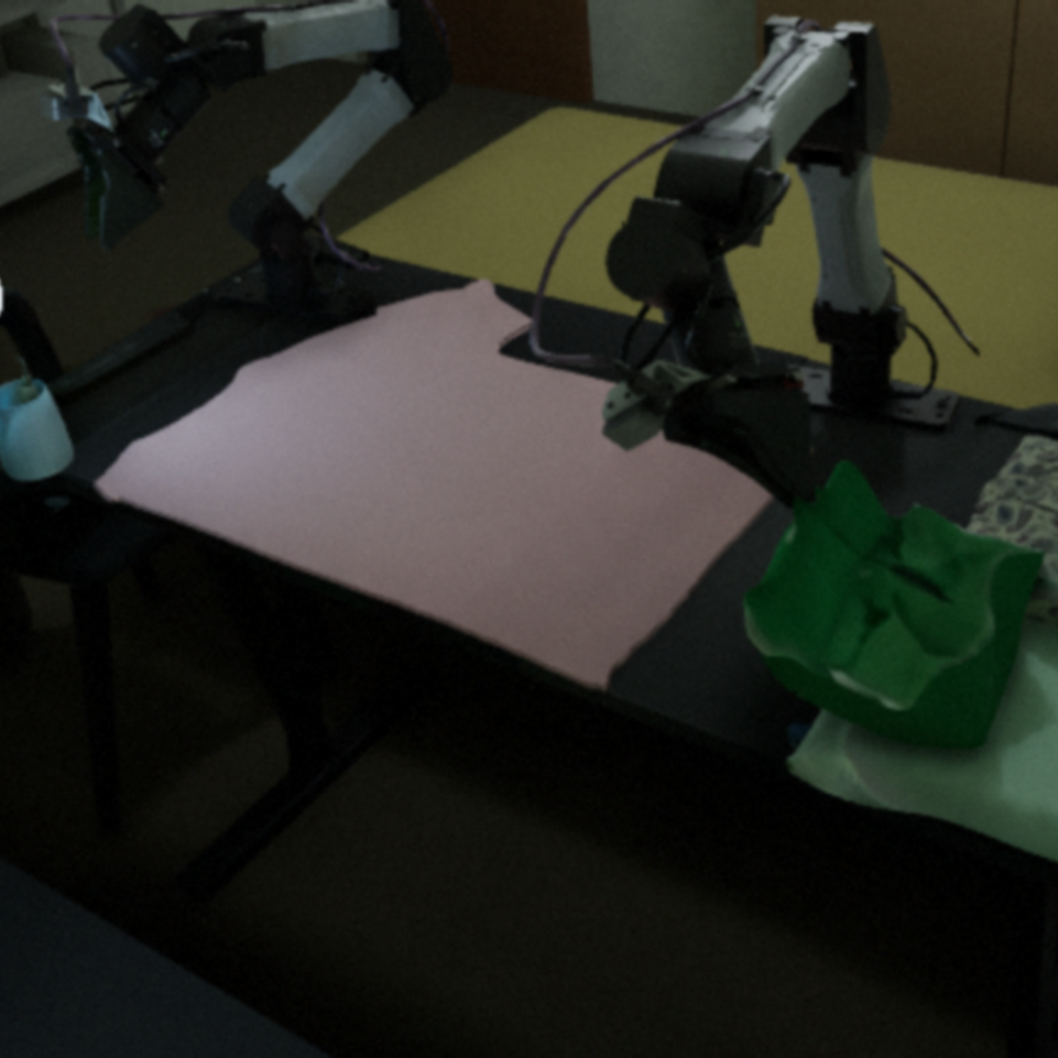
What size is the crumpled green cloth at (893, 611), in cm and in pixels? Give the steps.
True size ≈ 19.8 cm
Endpoints: (774, 557), (1013, 667)
Apparent size = √((1013 - 774)² + (667 - 557)²) = 263 px
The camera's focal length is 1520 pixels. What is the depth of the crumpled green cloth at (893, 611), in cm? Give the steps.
Distance from the camera = focal length × true size / apparent size = 1520 × 19.8 / 263 = 114.4 cm
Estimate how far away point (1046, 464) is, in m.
1.28
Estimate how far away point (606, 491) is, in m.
1.51
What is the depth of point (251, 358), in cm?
181.6
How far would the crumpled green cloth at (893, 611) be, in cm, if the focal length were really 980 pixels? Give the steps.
Distance from the camera = focal length × true size / apparent size = 980 × 19.8 / 263 = 73.8 cm
